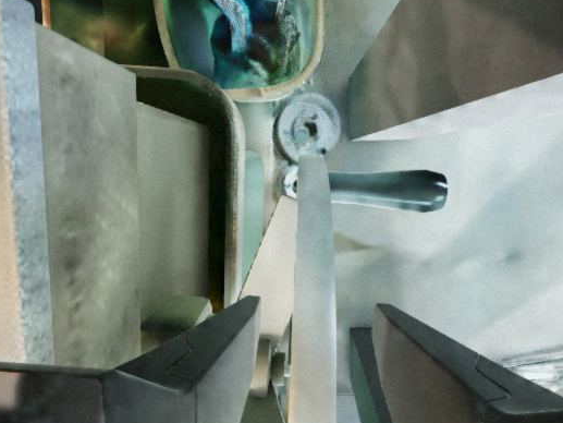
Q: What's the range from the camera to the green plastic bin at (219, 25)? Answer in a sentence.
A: The distance from the camera to the green plastic bin at (219, 25) is 0.697 meters.
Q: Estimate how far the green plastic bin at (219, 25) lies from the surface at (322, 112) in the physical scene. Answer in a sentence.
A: The vector from the surface at (322, 112) to the green plastic bin at (219, 25) has a length of 0.265 meters.
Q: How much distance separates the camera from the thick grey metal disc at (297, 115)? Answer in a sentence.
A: Relative to the camera, the thick grey metal disc at (297, 115) sits at a depth of 0.764 meters.
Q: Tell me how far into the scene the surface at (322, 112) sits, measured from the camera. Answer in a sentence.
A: The camera is separated from the surface at (322, 112) by 0.762 meters.
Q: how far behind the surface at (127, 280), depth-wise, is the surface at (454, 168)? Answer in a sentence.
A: Measured from the camera, the surface at (454, 168) sits behind the surface at (127, 280) by 0.666 meters.
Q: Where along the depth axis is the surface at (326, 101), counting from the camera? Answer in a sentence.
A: The range from the camera to the surface at (326, 101) is 0.822 meters.
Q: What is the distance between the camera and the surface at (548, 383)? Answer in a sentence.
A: The picture puts the surface at (548, 383) at a depth of 0.891 meters.
